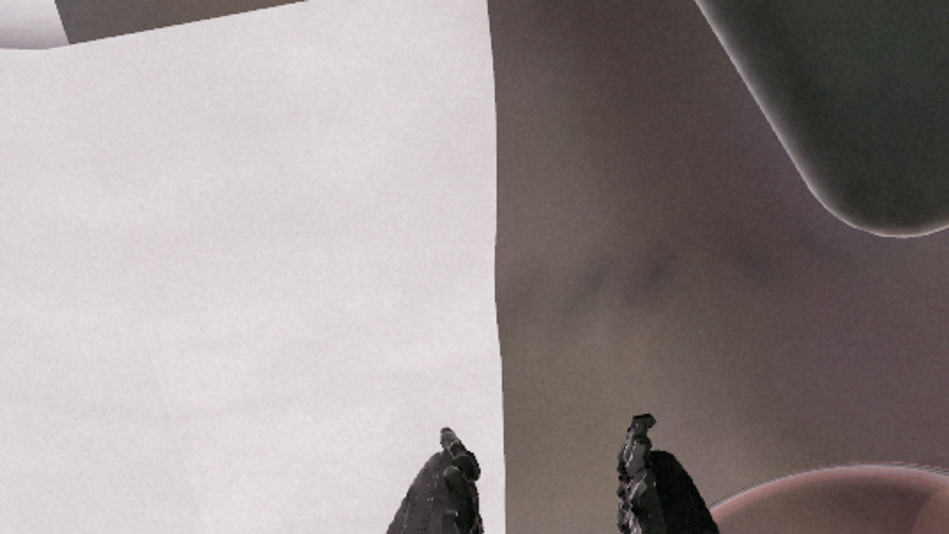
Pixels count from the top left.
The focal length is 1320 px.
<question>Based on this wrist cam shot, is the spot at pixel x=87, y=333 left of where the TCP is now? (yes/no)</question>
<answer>Yes</answer>
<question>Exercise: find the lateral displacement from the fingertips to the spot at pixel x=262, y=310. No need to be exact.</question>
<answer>Left by 3 centimeters</answer>
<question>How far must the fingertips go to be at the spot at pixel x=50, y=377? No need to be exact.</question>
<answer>Approximately 6 centimeters</answer>
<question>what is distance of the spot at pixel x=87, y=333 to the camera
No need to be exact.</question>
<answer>Approximately 14 centimeters</answer>
